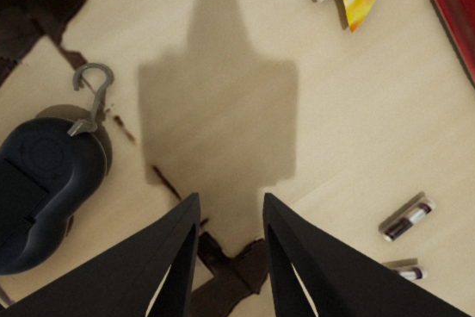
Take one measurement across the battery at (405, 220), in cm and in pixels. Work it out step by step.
True size ≈ 4.4 cm
Edge pixels: (384, 238), (431, 200)
Apparent size = √((431 − 384)² + (238 − 200)²) = 60 px
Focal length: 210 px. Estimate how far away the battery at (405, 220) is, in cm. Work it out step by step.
Depth = focal length × true size ÷ apparent size = 210 × 4.4 ÷ 60 = 15.4 cm
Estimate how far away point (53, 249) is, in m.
0.136
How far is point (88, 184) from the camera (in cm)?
12.8
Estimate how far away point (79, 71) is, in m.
0.135
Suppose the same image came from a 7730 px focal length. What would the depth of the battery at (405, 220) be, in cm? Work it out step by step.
Depth = focal length × true size ÷ apparent size = 7730 × 4.4 ÷ 60 = 566.9 cm
